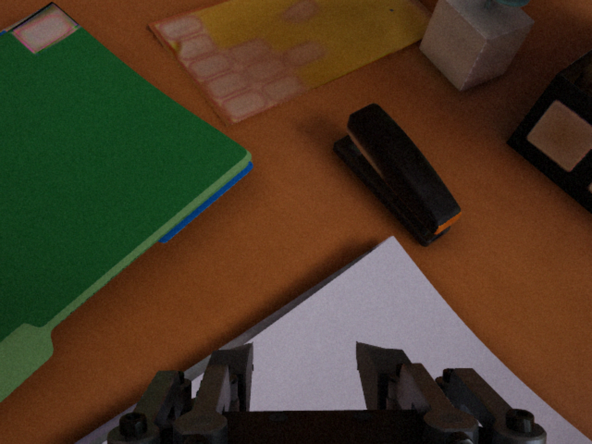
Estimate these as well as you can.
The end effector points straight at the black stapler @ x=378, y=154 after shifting 69 mm to the right and 88 mm up.
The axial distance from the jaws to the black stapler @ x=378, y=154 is 224 mm.
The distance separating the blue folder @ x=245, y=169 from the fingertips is 236 mm.
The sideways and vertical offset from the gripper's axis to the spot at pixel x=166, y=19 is 122 mm to the left and 225 mm up.
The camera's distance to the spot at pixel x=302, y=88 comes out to 538 mm.
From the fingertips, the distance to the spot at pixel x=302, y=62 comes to 388 mm.
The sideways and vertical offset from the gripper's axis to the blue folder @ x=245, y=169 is 36 mm to the left and 75 mm up.
